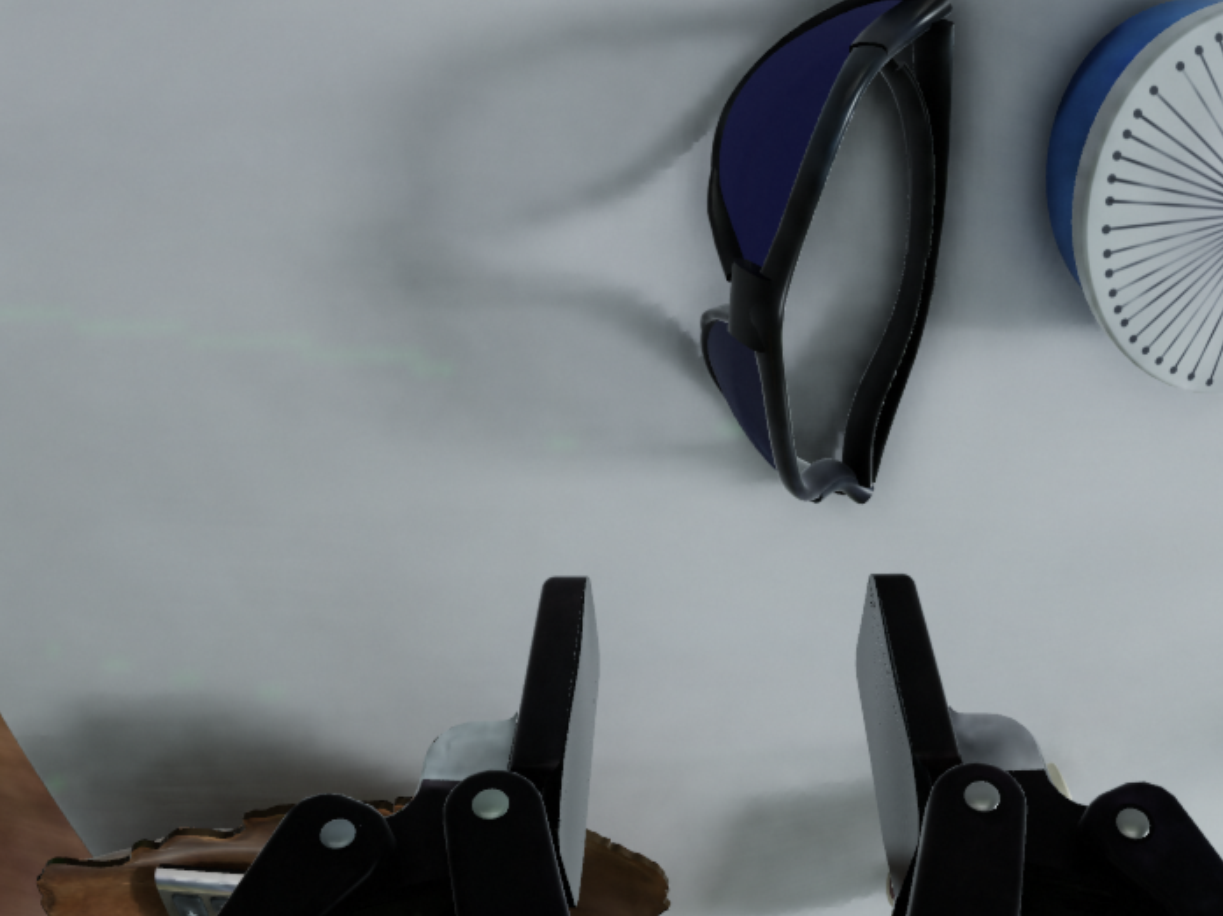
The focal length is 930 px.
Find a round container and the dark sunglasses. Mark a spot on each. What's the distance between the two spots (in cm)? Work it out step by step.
Round container: at (1188, 244), depth ≈ 19.5 cm
Dark sunglasses: at (750, 204), depth ≈ 19.4 cm
Gap across the image ≈ 10.5 cm
Depth gap = 19.5 − 19.4 = 0.1 cm
Distance = √(gap across the image² + depth gap²) = √(10.5² + 0.1²) = 10.5 cm
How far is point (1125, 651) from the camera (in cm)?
32.0
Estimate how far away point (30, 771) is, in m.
1.457
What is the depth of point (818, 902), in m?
0.403
